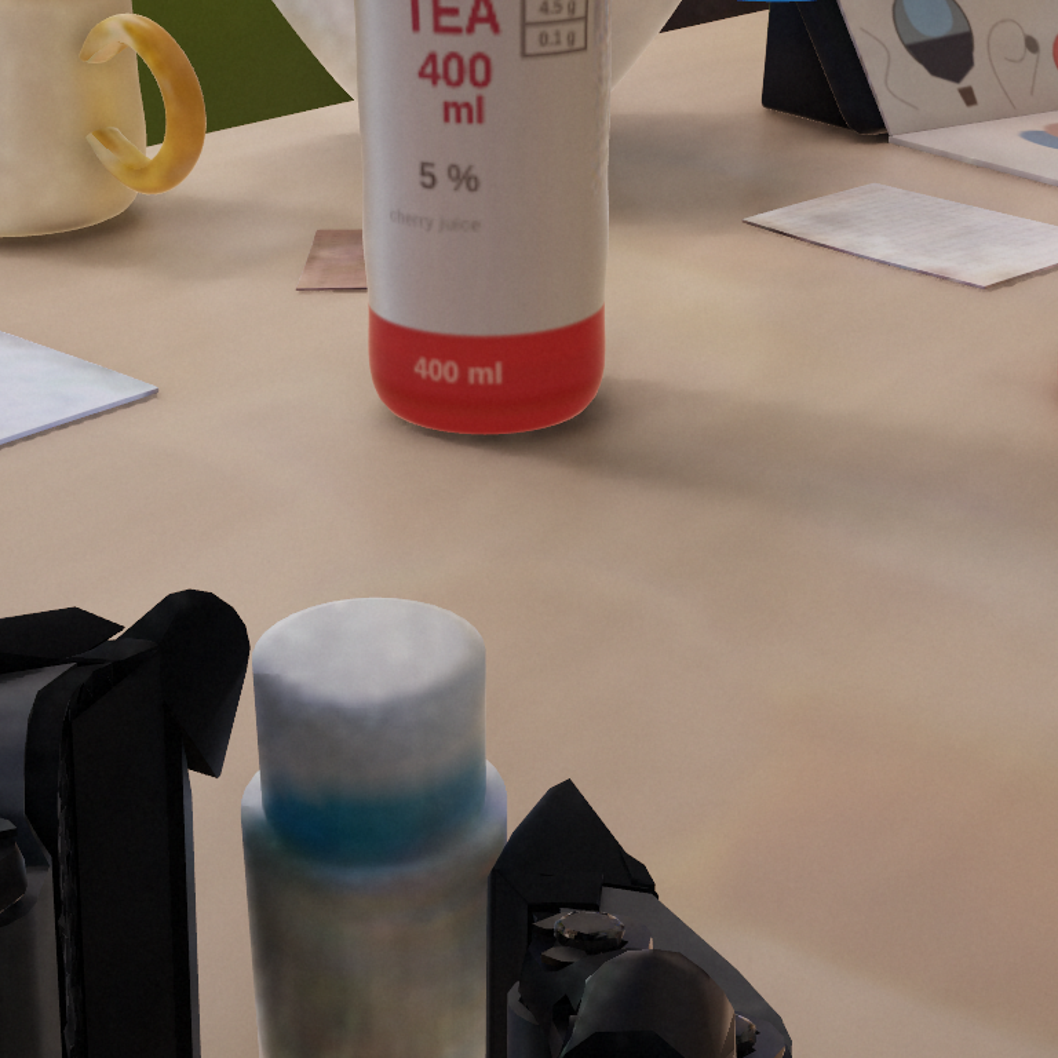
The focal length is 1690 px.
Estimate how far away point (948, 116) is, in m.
0.752
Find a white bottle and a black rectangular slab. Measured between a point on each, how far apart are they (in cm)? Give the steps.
White bottle: pixel (520, 353), depth ≈ 41.9 cm
Black rectangular slab: pixel (827, 90), depth ≈ 76.1 cm
Gap across the image ≈ 20.5 cm
Depth gap = 76.1 - 41.9 = 34.2 cm
Straight-line distance = √(gap across the image² + depth gap²) = √(20.5² + 34.2²) = 39.9 cm
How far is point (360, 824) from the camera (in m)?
0.154
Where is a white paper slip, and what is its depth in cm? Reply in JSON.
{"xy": [835, 218], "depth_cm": 61.7}
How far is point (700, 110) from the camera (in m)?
0.800
